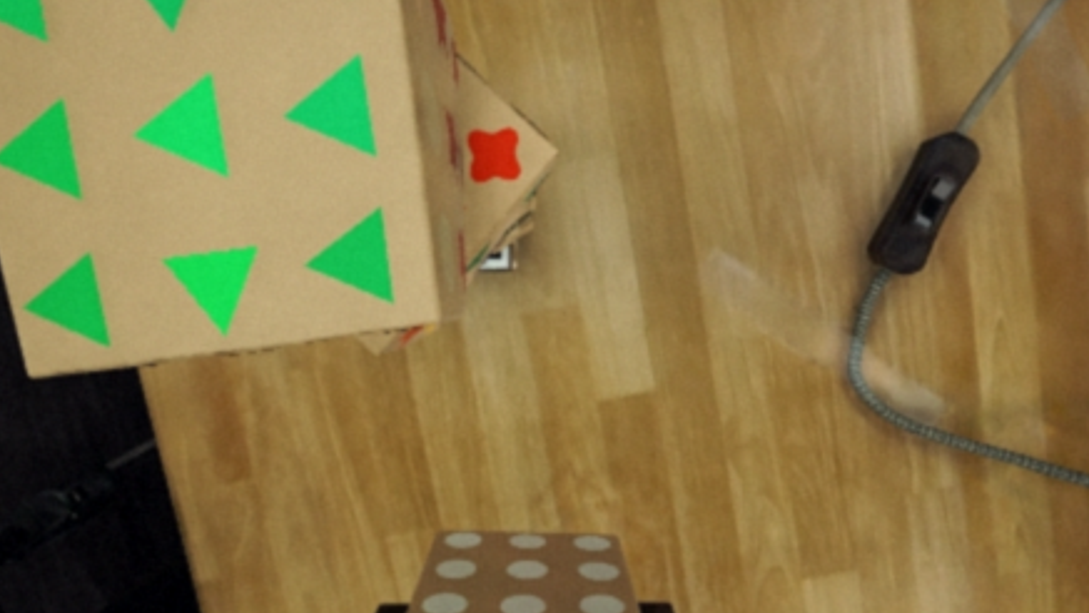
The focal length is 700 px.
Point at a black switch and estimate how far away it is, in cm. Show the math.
Pixel: (903, 245)
Edge pixels: (888, 271), (959, 134)
Apparent size = sqrt((959 - 888)^2 + (271 - 134)^2) = 154 px
True size ≈ 6.1 cm
Depth = focal length * true size / apparent size = 700 * 6.1 / 154 = 27.7 cm
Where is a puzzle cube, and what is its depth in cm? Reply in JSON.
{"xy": [320, 100], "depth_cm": 8.5}
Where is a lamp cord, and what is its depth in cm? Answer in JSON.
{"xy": [943, 437], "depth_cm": 30.5}
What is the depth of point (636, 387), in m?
0.32
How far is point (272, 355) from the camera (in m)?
0.32
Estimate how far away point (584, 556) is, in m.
0.10
